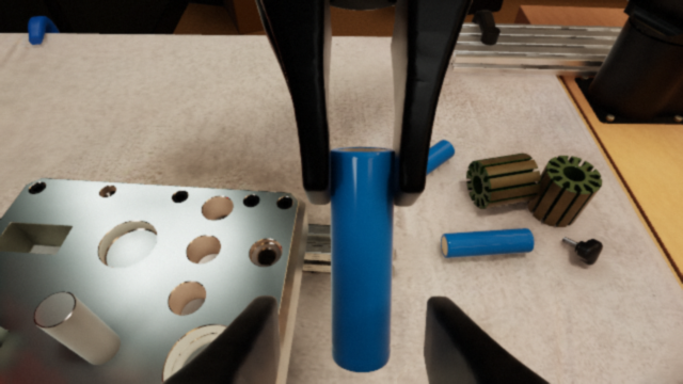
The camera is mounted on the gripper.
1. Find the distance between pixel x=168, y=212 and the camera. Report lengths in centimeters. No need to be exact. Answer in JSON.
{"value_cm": 25}
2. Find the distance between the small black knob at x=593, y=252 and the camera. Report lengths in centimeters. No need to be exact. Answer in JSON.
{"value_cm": 29}
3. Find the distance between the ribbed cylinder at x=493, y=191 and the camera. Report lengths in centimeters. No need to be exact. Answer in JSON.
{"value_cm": 31}
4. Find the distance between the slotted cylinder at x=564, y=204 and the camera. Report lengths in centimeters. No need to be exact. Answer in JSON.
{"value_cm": 31}
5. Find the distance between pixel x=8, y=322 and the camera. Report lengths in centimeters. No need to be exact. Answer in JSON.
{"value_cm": 21}
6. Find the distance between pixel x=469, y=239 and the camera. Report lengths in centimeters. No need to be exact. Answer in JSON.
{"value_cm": 30}
